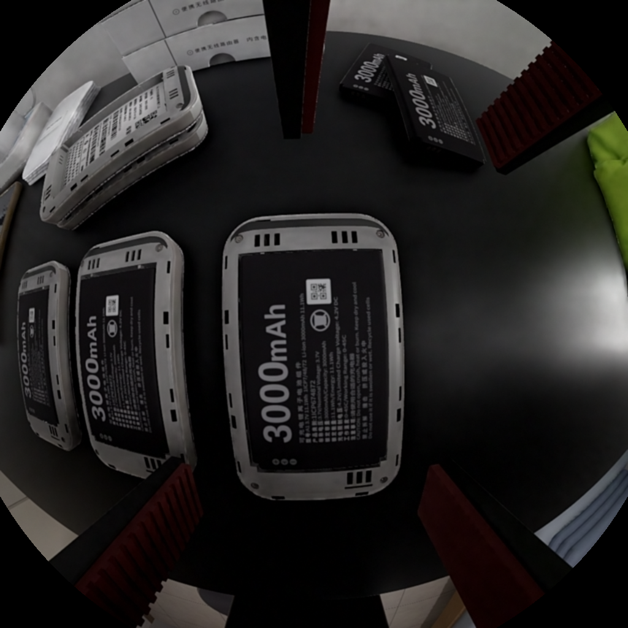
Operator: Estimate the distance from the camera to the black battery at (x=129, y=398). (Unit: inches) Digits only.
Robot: 3.0
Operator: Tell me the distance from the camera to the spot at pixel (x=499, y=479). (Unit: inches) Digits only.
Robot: 3.6
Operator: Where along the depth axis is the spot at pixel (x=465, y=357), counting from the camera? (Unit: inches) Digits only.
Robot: 3.7
